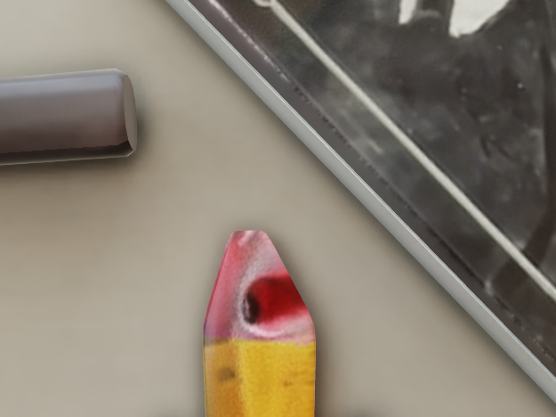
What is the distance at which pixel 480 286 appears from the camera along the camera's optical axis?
0.169m

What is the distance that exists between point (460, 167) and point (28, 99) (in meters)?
0.140

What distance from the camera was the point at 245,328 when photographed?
0.575 feet

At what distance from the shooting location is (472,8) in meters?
0.183

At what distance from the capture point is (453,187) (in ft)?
0.569

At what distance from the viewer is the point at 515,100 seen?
17.9 cm

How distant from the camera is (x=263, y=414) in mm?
170

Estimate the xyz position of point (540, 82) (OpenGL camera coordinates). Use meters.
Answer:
(0.087, 0.042, -0.180)

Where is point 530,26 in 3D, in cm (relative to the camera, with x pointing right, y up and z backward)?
(8.5, 6.1, -18.3)

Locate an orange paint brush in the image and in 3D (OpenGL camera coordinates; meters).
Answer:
(267, 355), at (-0.004, -0.048, -0.174)

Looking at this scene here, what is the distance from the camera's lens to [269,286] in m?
0.178

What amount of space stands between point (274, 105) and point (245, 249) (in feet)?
0.168

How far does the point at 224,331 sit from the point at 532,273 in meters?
0.100

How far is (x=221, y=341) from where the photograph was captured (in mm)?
176

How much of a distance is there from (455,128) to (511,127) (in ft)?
0.059
